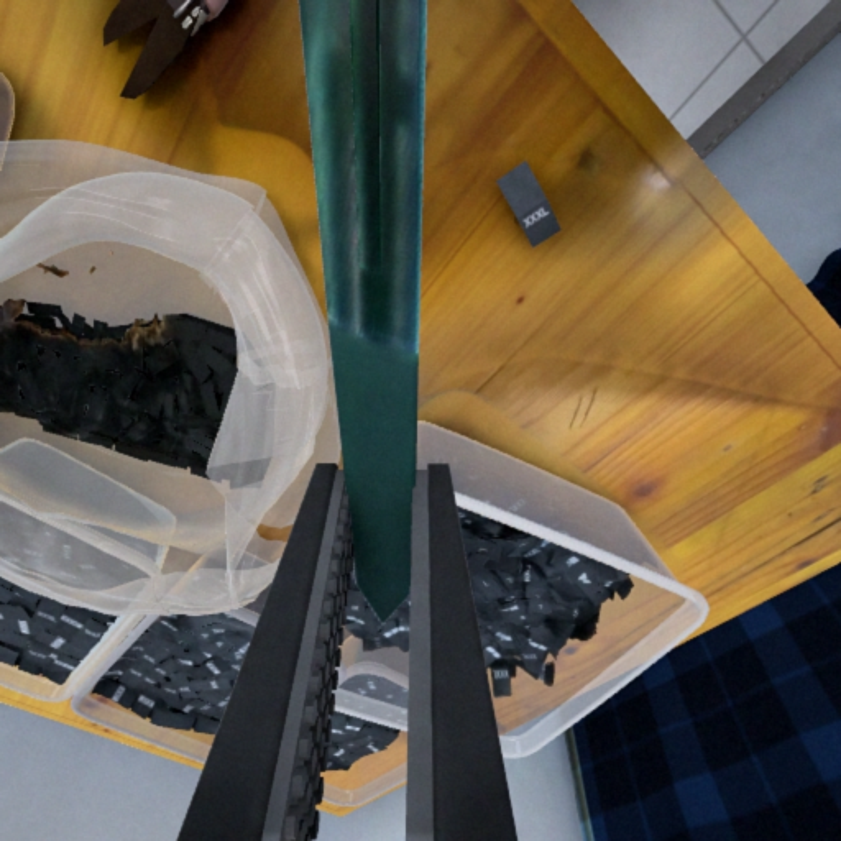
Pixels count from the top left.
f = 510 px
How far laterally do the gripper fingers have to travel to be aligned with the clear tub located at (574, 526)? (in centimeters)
8.0 right
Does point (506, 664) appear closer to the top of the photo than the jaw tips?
Nope.
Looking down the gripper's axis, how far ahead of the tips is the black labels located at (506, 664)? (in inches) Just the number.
4.2
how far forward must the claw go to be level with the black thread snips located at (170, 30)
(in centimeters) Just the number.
14.3
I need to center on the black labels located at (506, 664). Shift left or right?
right
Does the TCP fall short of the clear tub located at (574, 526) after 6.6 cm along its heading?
Yep.
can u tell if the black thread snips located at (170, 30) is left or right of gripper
left
